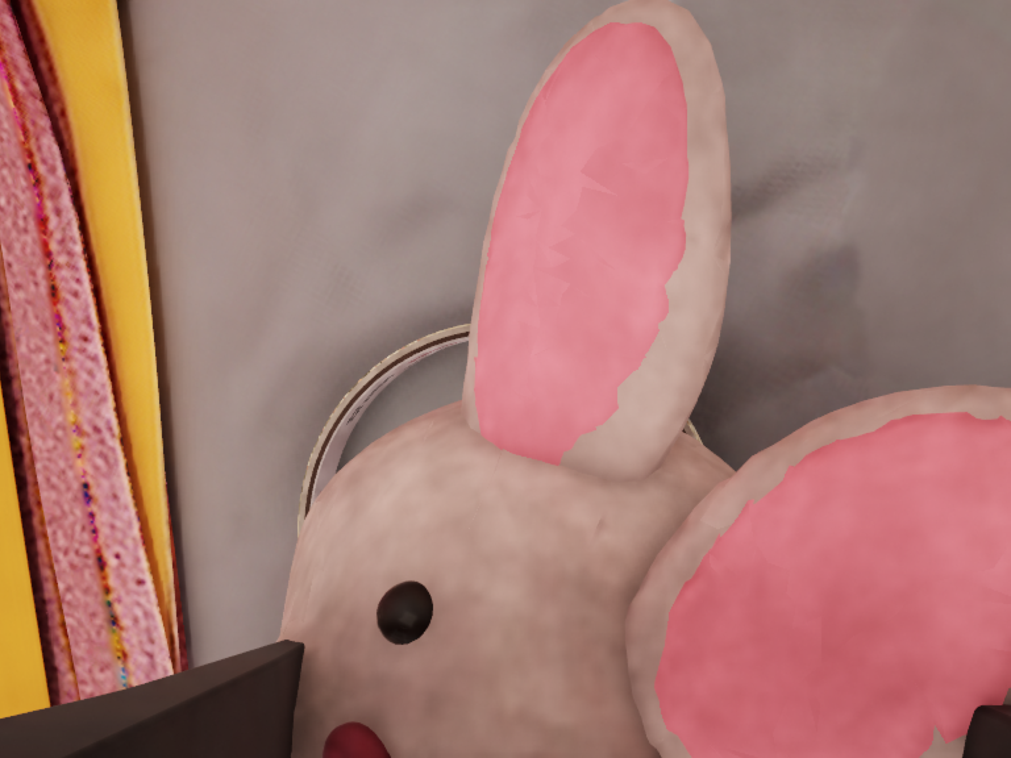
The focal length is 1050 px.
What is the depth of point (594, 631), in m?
0.088
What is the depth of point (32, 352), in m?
0.210
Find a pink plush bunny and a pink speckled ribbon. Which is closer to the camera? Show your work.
Pink plush bunny: at (594, 307), depth: about 9.3 cm
Pink speckled ribbon: at (102, 591), depth: about 21.0 cm
Depths: 9.3 < 21.0
Closer to the camera: pink plush bunny
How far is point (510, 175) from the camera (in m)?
0.098
